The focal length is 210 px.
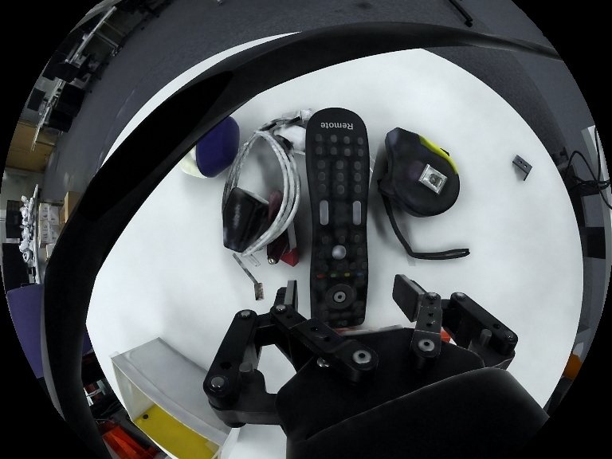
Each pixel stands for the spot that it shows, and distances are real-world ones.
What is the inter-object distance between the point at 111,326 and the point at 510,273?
707 millimetres

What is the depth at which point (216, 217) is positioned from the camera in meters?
0.234

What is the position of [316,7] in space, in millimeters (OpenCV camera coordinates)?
(80, -1659, 959)

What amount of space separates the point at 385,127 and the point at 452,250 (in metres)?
0.146

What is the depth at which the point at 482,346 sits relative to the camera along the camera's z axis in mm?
65

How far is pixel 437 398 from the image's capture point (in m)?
0.026

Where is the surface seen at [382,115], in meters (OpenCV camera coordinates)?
(0.083, -0.125, 0.198)

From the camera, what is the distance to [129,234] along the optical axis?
0.271 metres

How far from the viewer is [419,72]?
0.187 m

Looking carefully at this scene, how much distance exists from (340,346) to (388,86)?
0.259 meters

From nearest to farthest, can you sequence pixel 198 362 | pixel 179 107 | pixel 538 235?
pixel 179 107
pixel 538 235
pixel 198 362

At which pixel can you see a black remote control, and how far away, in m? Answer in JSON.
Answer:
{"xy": [326, 139], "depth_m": 0.151}

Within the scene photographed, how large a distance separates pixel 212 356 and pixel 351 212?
26.1 centimetres

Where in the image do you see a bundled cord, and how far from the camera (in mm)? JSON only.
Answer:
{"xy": [245, 223], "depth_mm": 173}

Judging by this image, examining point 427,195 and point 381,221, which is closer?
point 427,195

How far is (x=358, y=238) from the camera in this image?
0.165 m

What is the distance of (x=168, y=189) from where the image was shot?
251 millimetres

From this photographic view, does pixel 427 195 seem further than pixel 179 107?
Yes

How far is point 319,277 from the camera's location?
169mm
